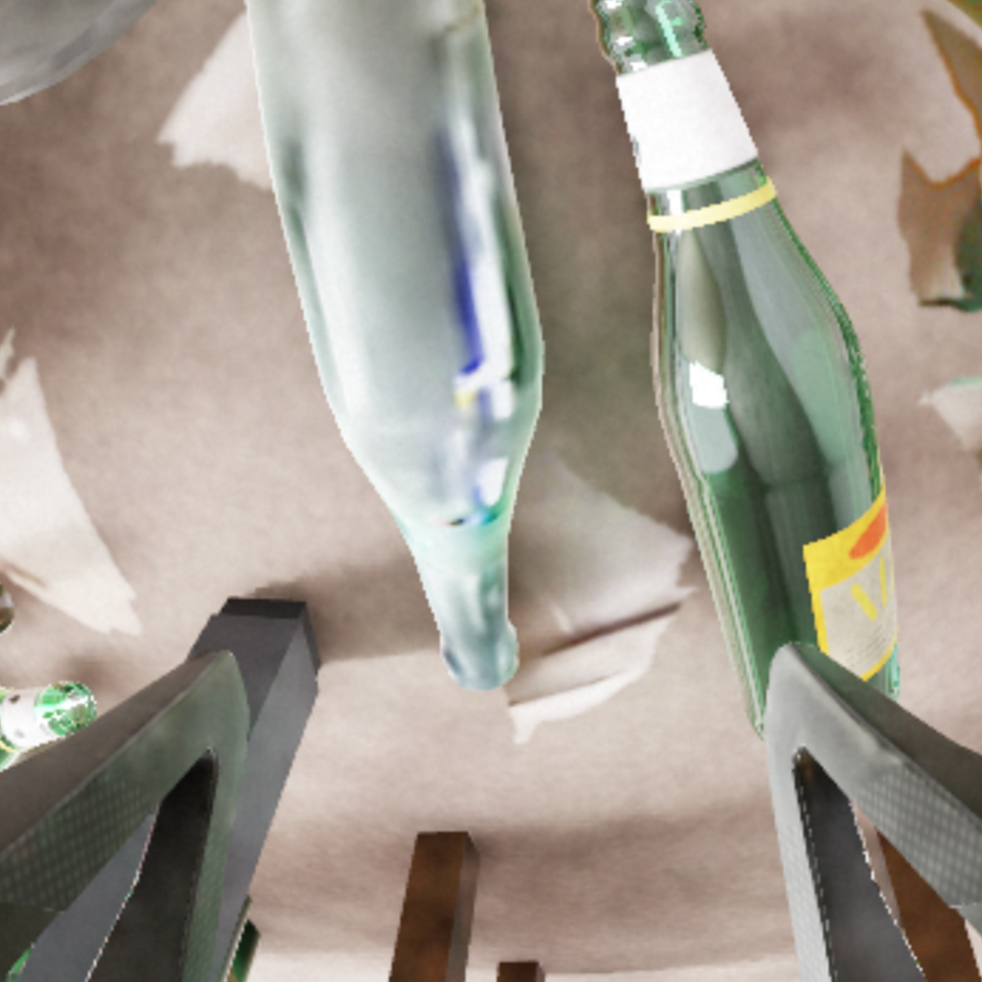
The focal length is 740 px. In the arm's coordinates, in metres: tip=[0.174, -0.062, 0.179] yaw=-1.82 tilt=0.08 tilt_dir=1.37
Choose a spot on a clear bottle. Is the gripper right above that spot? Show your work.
Clear bottle: at (327, 80)
Where the gripper would land: (539, 363)
Offset right in the picture ~ -0.051 m
Offset up in the picture ~ 0.081 m
Picture right, in the arm's axes = (cos(yaw), sin(yaw)) = (cos(-1.82), sin(-1.82)) = (-0.247, -0.969)
Picture up, in the arm's axes = (-sin(yaw), cos(yaw)) = (0.969, -0.247)
Move = offset right * picture right + offset up * picture up = -0.051 * (-0.247, -0.969) + 0.081 * (0.969, -0.247) = (0.091, 0.029) m
New position = tip + move = (0.174, -0.062) + (0.091, 0.029) = (0.265, -0.033) m
Distance to move = sqrt(0.091**2 + 0.029**2) = 0.096 m
Lined up (within 0.02 m)? 0.096 >= 0.02, so no
